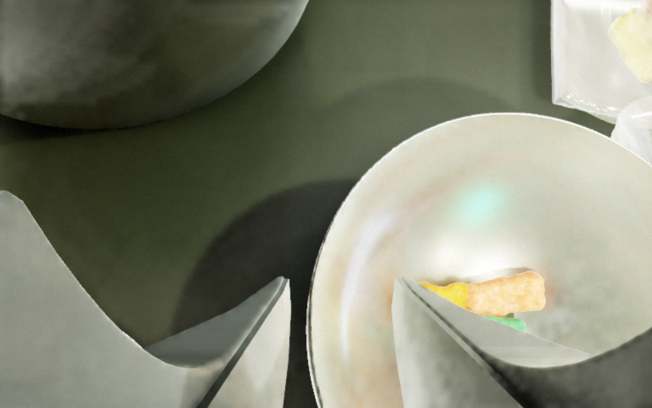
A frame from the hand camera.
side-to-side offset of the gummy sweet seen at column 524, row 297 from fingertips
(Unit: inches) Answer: Looks like 2.5 in right.
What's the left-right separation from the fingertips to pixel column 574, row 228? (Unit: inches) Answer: That's 3.1 in right.
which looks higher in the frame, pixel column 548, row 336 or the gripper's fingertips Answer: In the frame, the gripper's fingertips appear higher than pixel column 548, row 336.
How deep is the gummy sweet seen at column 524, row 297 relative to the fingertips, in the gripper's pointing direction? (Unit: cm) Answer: 4.1 cm along the approach axis.
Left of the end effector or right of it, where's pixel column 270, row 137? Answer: Left, judging by the image.
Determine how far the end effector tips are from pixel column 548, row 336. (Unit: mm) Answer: Roughly 106 mm.
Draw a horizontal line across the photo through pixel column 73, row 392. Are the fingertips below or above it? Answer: The fingertips appear above pixel column 73, row 392 in the photo.
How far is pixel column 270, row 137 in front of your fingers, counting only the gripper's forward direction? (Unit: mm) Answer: Roughly 94 mm ahead of the tips.
